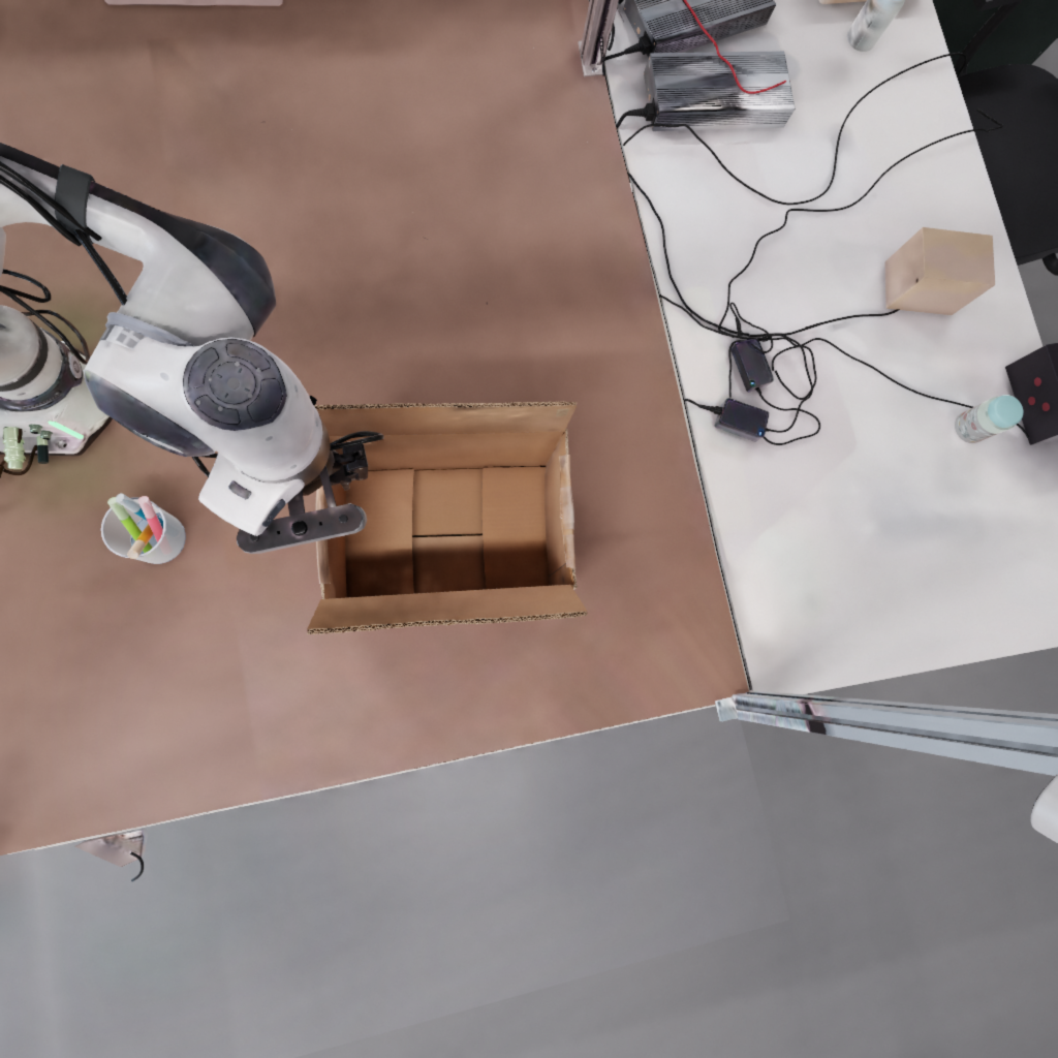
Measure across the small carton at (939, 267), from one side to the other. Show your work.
Real size ~ 15.7 cm
Edges: (935, 313), (944, 229)
Apparent size = sqrt((944 - 935)**2 + (313 - 229)**2) = 84 px
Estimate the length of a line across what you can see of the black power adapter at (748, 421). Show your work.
Real size ~ 8.3 cm
Edges: (721, 412), (766, 428)
Apparent size = sqrt((766 - 721)**2 + (428 - 412)**2) = 48 px
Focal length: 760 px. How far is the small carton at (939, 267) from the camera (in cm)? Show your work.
Distance from the camera = focal length * real size / apparent size = 760 * 15.7 / 84 = 142.0 cm
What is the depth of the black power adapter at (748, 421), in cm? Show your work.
Distance from the camera = focal length * real size / apparent size = 760 * 8.3 / 48 = 131.4 cm
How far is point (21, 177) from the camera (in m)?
0.550
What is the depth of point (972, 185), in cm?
147.7
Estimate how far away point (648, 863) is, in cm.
188.8
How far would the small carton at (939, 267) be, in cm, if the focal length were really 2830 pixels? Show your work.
Distance from the camera = focal length * real size / apparent size = 2830 * 15.7 / 84 = 528.9 cm
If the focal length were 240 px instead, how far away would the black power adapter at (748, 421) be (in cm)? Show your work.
Distance from the camera = focal length * real size / apparent size = 240 * 8.3 / 48 = 41.5 cm
